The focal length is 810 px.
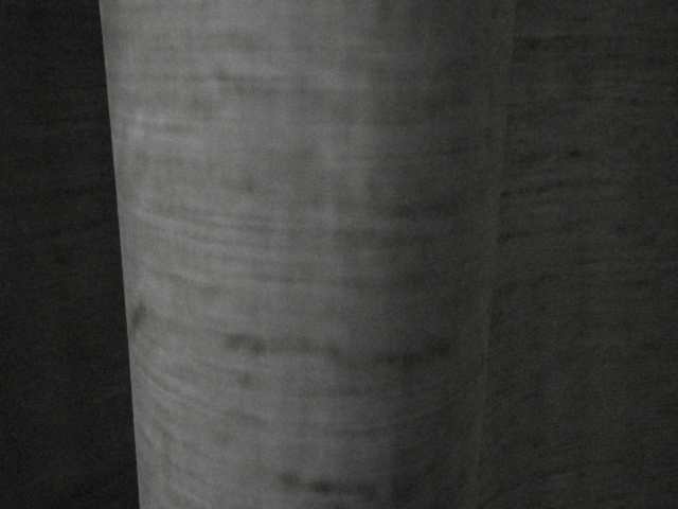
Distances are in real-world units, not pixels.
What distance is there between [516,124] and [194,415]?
0.136m

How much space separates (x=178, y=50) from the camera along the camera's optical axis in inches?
2.43

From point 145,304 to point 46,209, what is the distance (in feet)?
0.259

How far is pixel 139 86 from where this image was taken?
67mm

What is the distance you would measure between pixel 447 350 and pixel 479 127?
19 millimetres

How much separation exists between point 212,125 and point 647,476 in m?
0.204

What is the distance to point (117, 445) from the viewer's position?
6.35 inches

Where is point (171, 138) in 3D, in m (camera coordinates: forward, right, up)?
(0.064, -0.013, 0.009)

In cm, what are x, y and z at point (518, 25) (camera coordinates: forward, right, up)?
(18.0, 4.0, 5.1)

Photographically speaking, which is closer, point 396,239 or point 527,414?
point 396,239

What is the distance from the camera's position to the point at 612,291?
20.8cm

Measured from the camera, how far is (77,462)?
0.509 ft

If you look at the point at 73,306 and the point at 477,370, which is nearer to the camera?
the point at 477,370

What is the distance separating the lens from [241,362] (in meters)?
0.065

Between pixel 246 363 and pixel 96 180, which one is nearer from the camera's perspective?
pixel 246 363

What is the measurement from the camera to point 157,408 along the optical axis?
0.241 feet

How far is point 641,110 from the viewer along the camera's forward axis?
0.196 metres

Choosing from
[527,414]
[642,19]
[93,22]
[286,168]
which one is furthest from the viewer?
[527,414]

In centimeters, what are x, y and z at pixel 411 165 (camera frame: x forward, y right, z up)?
(6.1, 0.5, 0.7)

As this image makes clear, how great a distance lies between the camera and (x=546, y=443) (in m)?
0.216

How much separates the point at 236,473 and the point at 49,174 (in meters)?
0.091

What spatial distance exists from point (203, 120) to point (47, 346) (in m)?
0.098

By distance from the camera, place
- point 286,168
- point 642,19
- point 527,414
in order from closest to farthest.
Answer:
point 286,168, point 642,19, point 527,414
